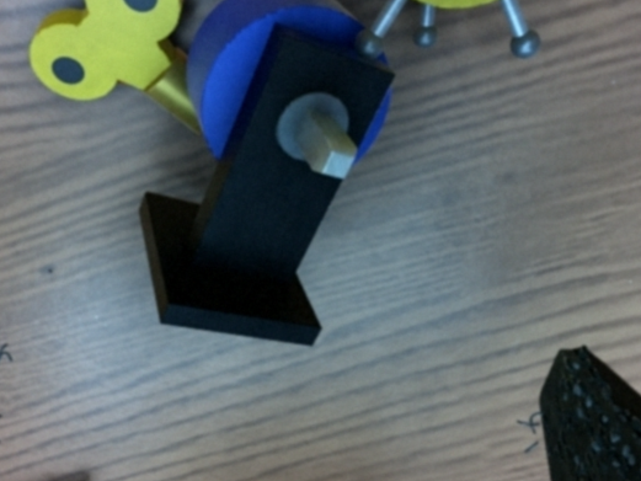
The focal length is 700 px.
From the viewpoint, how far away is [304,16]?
0.166 metres

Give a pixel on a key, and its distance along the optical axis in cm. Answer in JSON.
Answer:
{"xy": [127, 7], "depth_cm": 17.8}

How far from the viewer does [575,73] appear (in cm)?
21.6

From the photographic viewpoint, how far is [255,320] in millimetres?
182

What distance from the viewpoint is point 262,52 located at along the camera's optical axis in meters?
0.167

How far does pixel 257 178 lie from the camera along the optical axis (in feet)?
0.572

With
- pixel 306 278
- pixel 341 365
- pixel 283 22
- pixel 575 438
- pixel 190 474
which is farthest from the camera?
pixel 190 474

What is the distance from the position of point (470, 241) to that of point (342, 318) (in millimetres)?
53

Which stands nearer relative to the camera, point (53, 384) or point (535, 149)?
point (535, 149)

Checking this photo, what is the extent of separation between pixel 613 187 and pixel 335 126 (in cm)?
11.8

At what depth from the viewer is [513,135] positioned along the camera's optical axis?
22.6 cm

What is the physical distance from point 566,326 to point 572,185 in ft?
0.193

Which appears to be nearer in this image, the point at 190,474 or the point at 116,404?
the point at 116,404

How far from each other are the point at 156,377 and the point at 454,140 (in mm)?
142

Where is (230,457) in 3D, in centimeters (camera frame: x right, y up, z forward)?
(-3.8, -9.1, 29.3)

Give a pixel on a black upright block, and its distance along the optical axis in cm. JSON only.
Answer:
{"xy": [260, 209], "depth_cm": 18.0}

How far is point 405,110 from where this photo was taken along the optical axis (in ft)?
0.720

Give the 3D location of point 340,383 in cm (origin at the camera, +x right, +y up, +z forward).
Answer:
(0.8, -5.6, 27.5)

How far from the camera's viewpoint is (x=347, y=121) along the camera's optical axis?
17.1 cm
